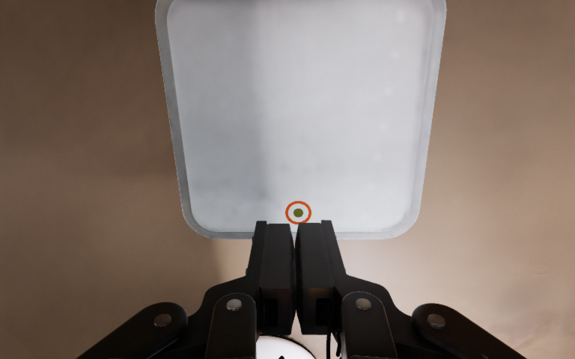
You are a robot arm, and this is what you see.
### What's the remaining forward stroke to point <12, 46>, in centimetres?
17.2 centimetres

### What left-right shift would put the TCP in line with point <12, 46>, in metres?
0.245 metres left

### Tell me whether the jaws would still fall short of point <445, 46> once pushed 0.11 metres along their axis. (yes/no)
yes

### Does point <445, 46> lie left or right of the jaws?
right

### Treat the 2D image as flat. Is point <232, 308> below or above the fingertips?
below

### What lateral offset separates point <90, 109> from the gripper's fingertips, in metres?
0.186 metres left

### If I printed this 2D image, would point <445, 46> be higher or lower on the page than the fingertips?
higher

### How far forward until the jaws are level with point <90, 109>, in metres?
0.171 metres

